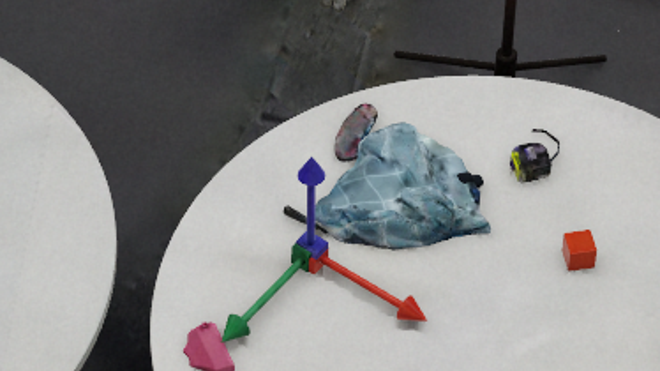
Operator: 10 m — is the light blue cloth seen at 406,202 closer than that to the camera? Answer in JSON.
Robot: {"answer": true}
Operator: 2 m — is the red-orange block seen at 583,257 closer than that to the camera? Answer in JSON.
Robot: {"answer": false}
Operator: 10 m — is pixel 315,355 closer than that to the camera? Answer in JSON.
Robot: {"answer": true}
